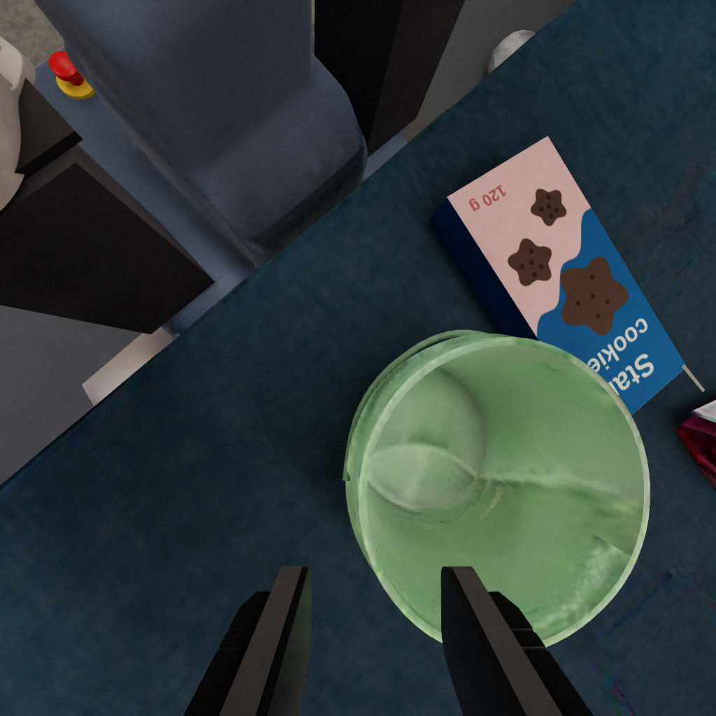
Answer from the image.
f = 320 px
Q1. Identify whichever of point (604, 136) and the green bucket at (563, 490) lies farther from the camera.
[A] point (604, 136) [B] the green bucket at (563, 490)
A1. A

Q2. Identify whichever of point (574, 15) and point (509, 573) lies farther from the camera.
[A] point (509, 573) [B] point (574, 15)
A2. B

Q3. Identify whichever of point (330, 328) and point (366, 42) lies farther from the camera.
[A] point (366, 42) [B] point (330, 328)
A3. A

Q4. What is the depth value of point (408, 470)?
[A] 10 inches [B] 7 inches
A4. A

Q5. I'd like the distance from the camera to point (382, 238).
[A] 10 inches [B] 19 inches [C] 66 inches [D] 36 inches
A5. A

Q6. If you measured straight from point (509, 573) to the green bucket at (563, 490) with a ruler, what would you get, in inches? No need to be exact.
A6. 2 inches.

